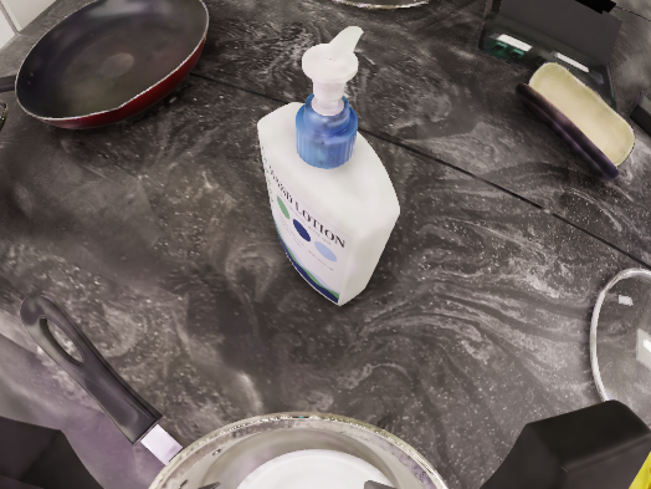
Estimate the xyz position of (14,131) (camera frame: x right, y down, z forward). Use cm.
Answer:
(-39.6, -14.4, 38.4)

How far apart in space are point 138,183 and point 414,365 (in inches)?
11.97

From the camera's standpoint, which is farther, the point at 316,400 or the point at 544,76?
the point at 544,76

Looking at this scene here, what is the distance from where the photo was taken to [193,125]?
0.390 metres

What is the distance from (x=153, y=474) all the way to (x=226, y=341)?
126 mm

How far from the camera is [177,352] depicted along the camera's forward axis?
296 mm

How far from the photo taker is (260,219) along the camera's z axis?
1.143 ft

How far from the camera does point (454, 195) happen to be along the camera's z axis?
1.209ft

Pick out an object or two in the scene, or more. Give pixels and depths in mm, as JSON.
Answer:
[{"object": "glasses case", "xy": [578, 131], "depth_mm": 353}, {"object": "dark frying pan", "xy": [72, 85], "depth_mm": 413}, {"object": "white pump bottle", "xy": [337, 258], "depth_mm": 231}]

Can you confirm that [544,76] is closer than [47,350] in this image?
No

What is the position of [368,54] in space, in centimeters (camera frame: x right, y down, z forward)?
(5.8, -23.1, 44.8)

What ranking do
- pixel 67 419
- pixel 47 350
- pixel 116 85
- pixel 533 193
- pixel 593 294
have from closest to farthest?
1. pixel 47 350
2. pixel 67 419
3. pixel 593 294
4. pixel 533 193
5. pixel 116 85

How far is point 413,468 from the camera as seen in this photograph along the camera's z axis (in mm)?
192

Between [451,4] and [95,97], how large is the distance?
527 millimetres

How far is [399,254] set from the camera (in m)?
0.341

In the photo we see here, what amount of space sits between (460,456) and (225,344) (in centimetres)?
20.9

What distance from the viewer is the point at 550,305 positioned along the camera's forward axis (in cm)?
32.8

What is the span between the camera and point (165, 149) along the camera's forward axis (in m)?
0.376
